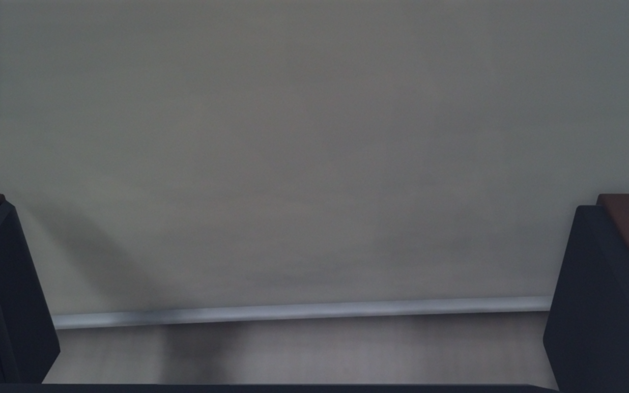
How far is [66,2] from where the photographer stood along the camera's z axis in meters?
0.073

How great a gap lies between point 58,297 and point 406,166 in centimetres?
7.0

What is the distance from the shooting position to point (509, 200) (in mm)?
102

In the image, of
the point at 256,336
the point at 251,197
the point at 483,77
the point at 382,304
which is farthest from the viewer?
the point at 256,336

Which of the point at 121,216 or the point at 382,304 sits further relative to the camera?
the point at 382,304

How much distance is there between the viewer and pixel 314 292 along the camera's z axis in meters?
0.126

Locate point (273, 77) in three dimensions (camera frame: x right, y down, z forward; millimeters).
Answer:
(-5, -13, 82)

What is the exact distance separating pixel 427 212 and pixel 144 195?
0.041 meters

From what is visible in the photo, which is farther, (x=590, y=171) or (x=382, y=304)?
(x=382, y=304)

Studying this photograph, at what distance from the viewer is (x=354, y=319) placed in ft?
0.486

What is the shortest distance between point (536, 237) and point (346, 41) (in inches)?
2.00

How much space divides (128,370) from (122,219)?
0.055 m

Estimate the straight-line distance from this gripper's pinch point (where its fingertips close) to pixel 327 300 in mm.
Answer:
31

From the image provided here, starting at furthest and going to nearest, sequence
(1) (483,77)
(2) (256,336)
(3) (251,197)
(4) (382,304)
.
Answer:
(2) (256,336)
(4) (382,304)
(3) (251,197)
(1) (483,77)

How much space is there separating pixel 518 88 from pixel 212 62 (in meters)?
0.035

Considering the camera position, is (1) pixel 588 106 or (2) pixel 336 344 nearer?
(1) pixel 588 106

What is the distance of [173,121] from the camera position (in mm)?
88

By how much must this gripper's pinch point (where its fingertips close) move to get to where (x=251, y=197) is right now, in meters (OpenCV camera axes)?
(-0.007, -0.011, 0.002)

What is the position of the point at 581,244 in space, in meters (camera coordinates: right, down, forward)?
(0.034, 0.006, 0.091)

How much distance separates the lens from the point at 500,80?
8.2cm

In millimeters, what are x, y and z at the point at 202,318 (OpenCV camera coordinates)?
(-20, 22, 131)

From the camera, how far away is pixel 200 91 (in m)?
0.084

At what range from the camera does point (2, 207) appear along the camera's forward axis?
3.56 inches

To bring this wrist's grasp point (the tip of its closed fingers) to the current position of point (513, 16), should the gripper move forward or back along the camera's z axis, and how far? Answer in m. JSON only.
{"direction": "back", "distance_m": 0.026}

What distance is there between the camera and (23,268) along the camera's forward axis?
0.093 metres

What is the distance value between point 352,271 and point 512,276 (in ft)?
0.089

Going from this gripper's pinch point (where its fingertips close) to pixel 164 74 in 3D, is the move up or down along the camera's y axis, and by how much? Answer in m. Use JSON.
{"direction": "up", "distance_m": 0.025}
